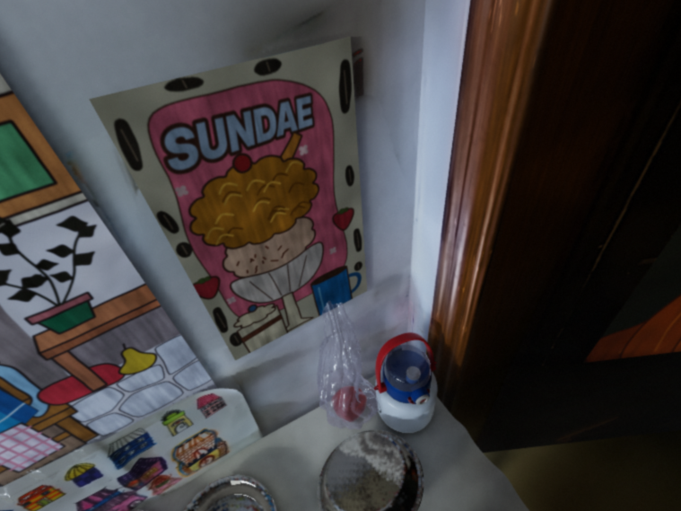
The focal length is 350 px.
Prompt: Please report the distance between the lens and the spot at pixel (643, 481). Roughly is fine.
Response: Measured from the camera, the spot at pixel (643, 481) is 102 cm away.

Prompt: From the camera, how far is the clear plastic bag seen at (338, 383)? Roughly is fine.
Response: From the lens, the clear plastic bag seen at (338, 383) is about 52 cm away.

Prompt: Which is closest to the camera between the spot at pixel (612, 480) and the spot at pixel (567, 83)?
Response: For the spot at pixel (612, 480) versus the spot at pixel (567, 83), closer to the camera is the spot at pixel (567, 83).

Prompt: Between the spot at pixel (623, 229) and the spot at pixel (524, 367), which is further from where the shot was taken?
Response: As for the spot at pixel (524, 367) and the spot at pixel (623, 229), the farther away is the spot at pixel (524, 367).

